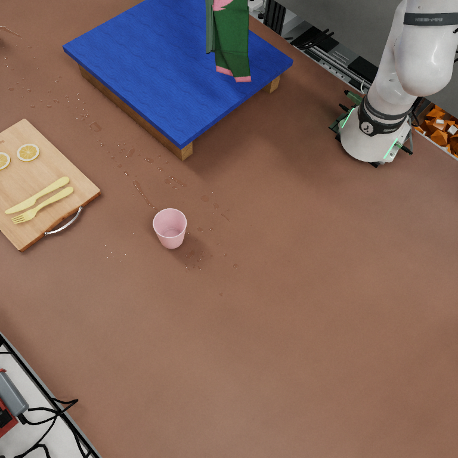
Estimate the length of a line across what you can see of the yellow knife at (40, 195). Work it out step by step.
Actual size ≈ 16.5 cm
Edges: (9, 214), (69, 178)
Size in pixels = √((69 - 9)² + (214 - 178)²) = 70 px
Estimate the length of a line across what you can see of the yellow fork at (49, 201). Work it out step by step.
Actual size ≈ 15.7 cm
Edges: (14, 222), (73, 189)
Size in pixels = √((73 - 14)² + (222 - 189)²) = 68 px
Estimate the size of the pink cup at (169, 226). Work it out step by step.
Actual size ≈ 10.1 cm
Edges: (169, 208), (169, 248)
Size in pixels = 248 - 208 = 40 px
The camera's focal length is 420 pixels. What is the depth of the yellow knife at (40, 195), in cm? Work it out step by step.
Distance = focal length · actual size / size in pixels = 420 · 16.5 / 70 = 99.0 cm
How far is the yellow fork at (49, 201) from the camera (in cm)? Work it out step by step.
Distance = focal length · actual size / size in pixels = 420 · 15.7 / 68 = 97.0 cm
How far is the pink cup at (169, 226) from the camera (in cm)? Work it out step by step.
Distance = focal length · actual size / size in pixels = 420 · 10.1 / 40 = 106.0 cm
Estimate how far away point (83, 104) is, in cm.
121.1
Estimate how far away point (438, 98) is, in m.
1.81
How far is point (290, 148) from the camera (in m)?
1.19
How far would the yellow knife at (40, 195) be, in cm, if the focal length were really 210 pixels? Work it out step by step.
Distance = focal length · actual size / size in pixels = 210 · 16.5 / 70 = 49.5 cm
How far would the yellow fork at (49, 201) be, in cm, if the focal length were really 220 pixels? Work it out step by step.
Distance = focal length · actual size / size in pixels = 220 · 15.7 / 68 = 50.8 cm
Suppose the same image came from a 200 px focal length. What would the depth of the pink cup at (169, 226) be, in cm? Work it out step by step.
Distance = focal length · actual size / size in pixels = 200 · 10.1 / 40 = 50.5 cm
